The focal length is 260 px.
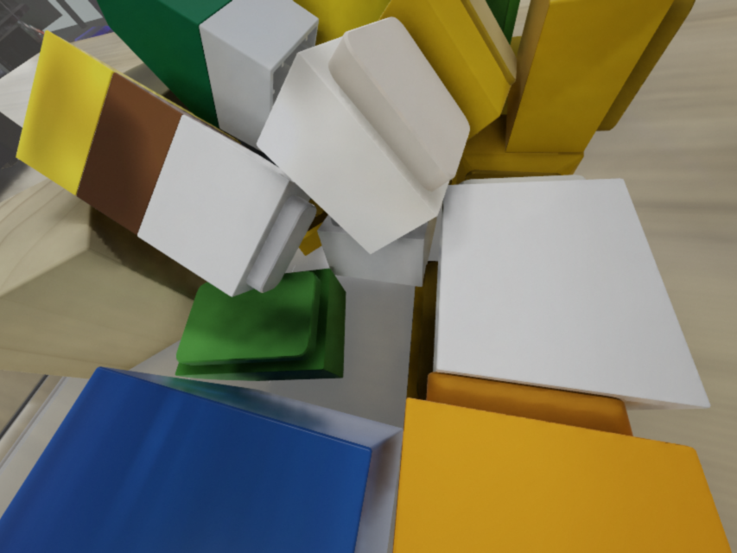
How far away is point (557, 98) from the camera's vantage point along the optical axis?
0.200 ft

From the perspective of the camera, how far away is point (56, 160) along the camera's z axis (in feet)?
0.21

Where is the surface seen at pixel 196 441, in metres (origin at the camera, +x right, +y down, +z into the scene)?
(-0.025, 0.024, 0.036)

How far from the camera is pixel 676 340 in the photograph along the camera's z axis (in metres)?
0.04

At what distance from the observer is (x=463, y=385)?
0.04 metres

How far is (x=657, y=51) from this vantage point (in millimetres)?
52

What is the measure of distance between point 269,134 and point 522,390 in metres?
0.06

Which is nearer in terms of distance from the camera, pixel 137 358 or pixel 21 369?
pixel 21 369

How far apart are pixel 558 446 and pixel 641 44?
0.242ft

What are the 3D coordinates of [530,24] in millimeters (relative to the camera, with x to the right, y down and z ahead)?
(40, -62, 64)

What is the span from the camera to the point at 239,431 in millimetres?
36

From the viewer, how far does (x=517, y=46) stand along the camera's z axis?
10.1 cm

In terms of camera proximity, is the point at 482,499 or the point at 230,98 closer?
the point at 482,499

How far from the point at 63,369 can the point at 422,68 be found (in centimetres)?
14.2

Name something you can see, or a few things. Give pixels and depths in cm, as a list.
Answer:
- striped toy [182,173]: 5.9 cm
- white brick [571,274]: 4.2 cm
- small green brick [301,345]: 6.9 cm

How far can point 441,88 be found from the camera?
0.175 feet

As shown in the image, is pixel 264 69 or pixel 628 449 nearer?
pixel 628 449
